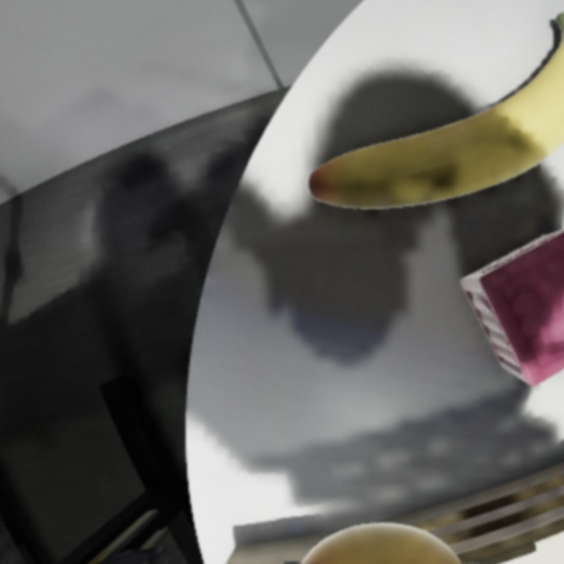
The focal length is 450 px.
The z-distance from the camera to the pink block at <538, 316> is 162 millimeters.
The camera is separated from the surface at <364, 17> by 234 millimeters.
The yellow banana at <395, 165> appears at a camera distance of 196 millimeters.
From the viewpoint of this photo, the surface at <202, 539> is 253 millimeters away.
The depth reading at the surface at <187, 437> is 254 millimeters.
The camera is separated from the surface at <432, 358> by 223 millimeters.
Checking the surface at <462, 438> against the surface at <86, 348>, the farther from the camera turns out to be the surface at <86, 348>.
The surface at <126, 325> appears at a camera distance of 1086 millimeters.
